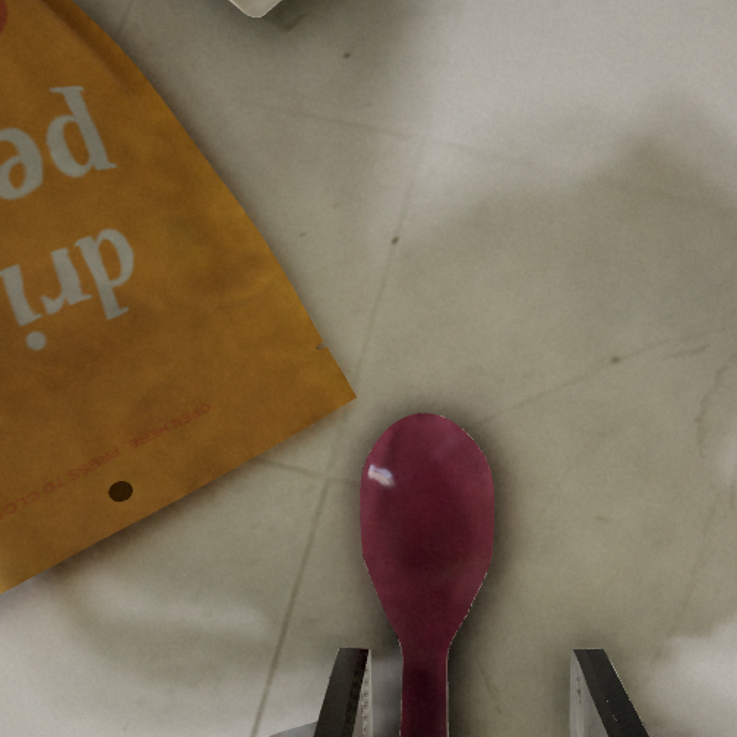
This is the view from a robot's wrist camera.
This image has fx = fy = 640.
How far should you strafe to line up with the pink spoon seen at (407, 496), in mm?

Roughly 16 mm left.

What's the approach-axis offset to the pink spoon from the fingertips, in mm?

Around 30 mm to go.

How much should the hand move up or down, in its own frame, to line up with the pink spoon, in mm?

I'd say 35 mm up.

